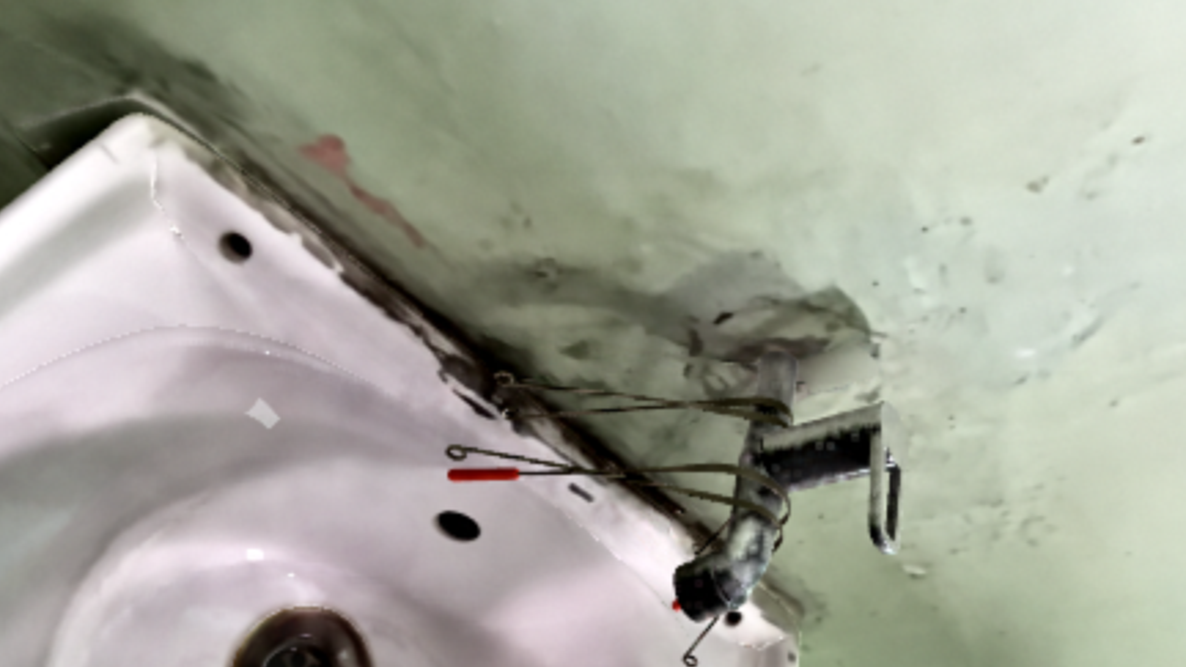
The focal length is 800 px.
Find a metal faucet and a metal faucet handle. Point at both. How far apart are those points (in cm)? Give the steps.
Metal faucet: at (739, 572), depth ≈ 27.2 cm
Metal faucet handle: at (860, 448), depth ≈ 27.1 cm
Offset in the image plane ≈ 5.9 cm
Depth offset = 27.2 - 27.1 = 0.1 cm
Straight-line distance = √(offset in the image plane² + depth offset²) = √(5.9² + 0.1²) = 5.9 cm
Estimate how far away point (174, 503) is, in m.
0.342
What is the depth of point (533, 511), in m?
0.405
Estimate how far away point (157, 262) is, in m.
0.298
